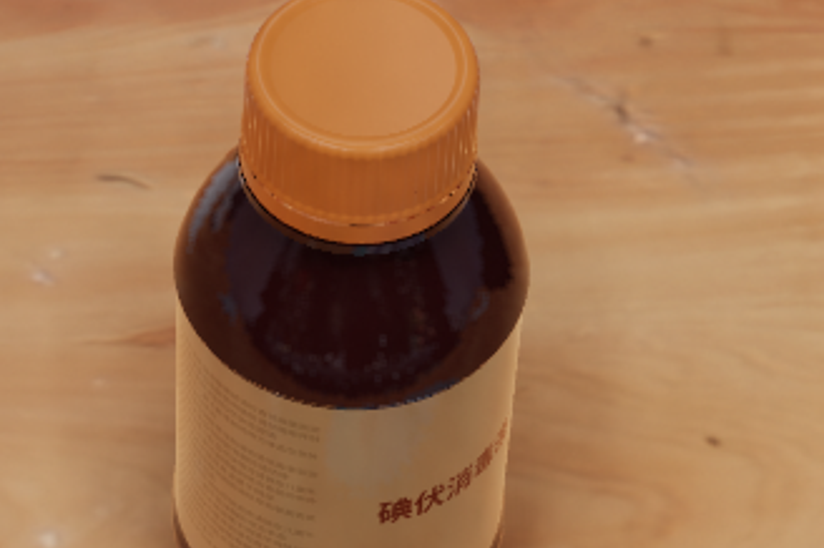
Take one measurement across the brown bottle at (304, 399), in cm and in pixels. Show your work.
Real size: about 4.3 cm
Edge pixels: (176, 390), (512, 415)
Size in pixels = sqrt((512 - 176)^2 + (415 - 390)^2) = 337 px
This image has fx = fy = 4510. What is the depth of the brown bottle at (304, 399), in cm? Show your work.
Depth = focal length * real size / size in pixels = 4510 * 4.3 / 337 = 57.5 cm
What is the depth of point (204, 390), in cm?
57.4
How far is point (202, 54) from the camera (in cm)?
67.3
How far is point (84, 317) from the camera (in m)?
0.643
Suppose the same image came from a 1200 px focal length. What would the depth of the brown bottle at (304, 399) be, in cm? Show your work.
Depth = focal length * real size / size in pixels = 1200 * 4.3 / 337 = 15.3 cm
